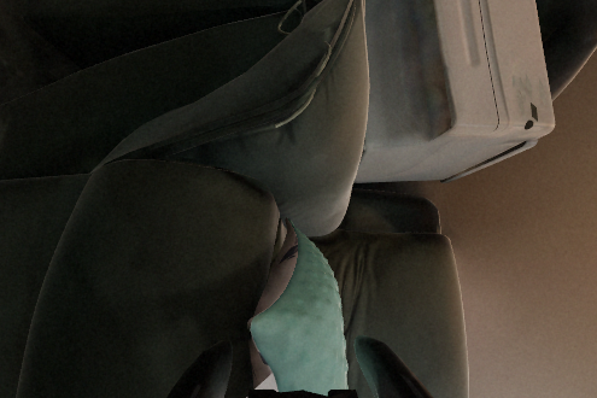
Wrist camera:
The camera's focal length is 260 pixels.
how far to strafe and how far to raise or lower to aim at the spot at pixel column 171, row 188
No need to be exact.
I'd say 10 cm to the left and 10 cm up.

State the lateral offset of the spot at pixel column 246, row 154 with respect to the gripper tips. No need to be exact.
4 cm to the left or so.

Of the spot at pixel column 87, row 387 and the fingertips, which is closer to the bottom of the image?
The spot at pixel column 87, row 387 is closer to the bottom edge than the fingertips.

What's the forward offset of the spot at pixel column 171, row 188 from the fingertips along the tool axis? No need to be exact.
7 cm along the approach axis.

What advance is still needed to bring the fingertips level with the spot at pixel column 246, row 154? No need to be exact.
About 10 cm, forward only.

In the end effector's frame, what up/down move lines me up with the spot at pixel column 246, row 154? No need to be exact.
The up/down offset of the spot at pixel column 246, row 154 from the tool axis, in gripper coordinates, is 13 cm up.

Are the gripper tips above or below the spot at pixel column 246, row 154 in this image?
In the image, the gripper tips are below the spot at pixel column 246, row 154.

